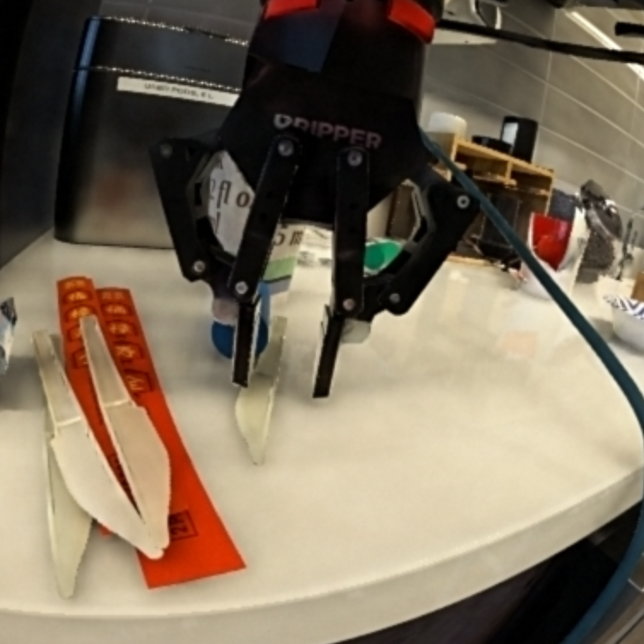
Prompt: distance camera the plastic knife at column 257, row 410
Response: 7.0 inches.

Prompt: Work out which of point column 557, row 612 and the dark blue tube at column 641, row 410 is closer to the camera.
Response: The dark blue tube at column 641, row 410.

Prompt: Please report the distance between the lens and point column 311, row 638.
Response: 4.4 inches.

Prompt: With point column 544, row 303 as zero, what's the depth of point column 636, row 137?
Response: 16.8 inches.

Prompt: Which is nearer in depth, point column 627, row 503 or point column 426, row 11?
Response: Point column 426, row 11.

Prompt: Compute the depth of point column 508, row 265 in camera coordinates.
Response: 26.0 inches.

